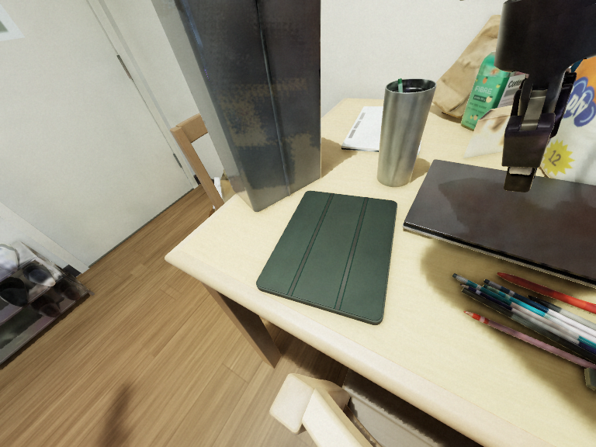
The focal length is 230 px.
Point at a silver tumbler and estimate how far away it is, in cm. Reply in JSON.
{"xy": [398, 140], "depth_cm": 42.4}
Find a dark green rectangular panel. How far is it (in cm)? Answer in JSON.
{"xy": [341, 251], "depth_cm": 38.3}
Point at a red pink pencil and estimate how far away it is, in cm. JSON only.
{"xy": [511, 332], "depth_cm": 27.3}
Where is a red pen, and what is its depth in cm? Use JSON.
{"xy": [563, 296], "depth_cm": 29.0}
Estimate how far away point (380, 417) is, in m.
0.466
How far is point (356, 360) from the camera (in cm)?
28.2
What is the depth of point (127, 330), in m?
1.167
